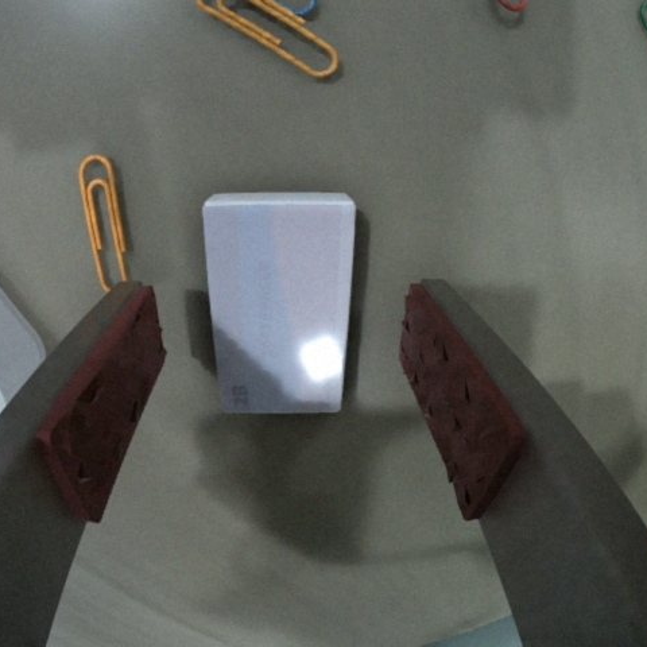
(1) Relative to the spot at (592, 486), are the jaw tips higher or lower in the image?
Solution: Higher
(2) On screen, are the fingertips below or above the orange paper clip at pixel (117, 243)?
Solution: Below
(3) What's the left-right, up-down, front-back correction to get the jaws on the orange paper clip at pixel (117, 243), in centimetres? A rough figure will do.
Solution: Left by 4 cm, up by 1 cm and forward by 1 cm
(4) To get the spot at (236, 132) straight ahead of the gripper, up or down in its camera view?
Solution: Up
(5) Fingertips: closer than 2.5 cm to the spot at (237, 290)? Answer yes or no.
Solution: Yes
